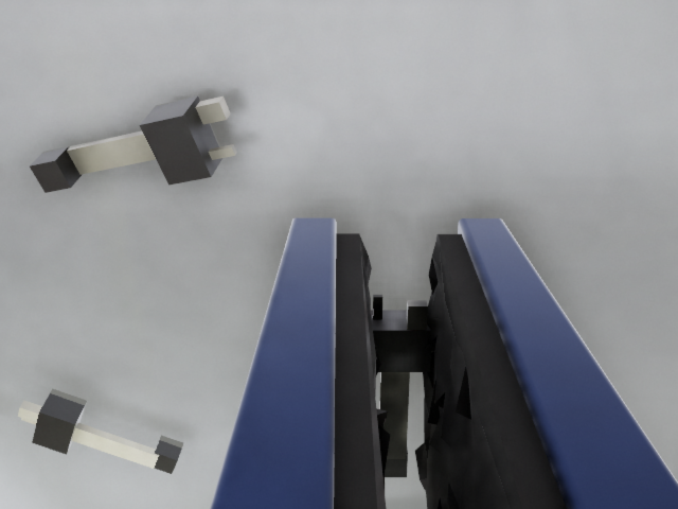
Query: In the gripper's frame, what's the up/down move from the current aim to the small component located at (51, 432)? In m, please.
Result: Down by 0.017 m.
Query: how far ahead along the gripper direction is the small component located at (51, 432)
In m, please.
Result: ~0.012 m.
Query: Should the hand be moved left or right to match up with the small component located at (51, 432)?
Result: Left.
